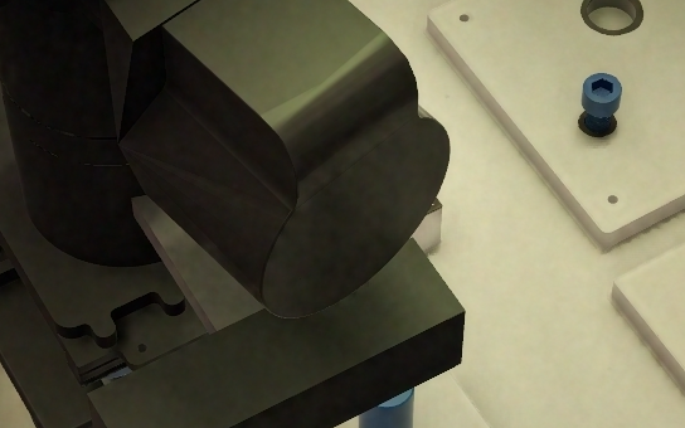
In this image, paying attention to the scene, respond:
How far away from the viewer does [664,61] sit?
30.89 inches

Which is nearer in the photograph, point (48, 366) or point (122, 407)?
point (122, 407)

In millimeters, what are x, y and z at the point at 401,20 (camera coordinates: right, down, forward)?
(21, -68, 807)

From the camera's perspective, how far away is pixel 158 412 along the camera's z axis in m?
0.543

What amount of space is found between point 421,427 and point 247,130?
228 mm

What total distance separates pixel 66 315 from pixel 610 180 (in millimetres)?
229

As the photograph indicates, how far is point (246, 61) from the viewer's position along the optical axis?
1.598 ft

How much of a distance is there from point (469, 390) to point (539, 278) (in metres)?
0.049

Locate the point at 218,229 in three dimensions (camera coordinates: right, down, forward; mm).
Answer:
(-27, 3, 505)

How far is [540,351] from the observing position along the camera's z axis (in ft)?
2.387

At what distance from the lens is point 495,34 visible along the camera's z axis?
79.2cm

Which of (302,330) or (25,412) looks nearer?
(302,330)

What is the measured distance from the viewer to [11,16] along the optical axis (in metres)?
0.530

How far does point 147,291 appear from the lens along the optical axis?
23.61 inches

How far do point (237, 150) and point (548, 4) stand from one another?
12.67 inches

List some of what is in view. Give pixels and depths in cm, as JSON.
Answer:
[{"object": "small blue fastener", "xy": [597, 90], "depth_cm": 76.0}]

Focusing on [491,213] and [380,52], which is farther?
[491,213]

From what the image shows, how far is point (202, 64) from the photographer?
0.487 metres
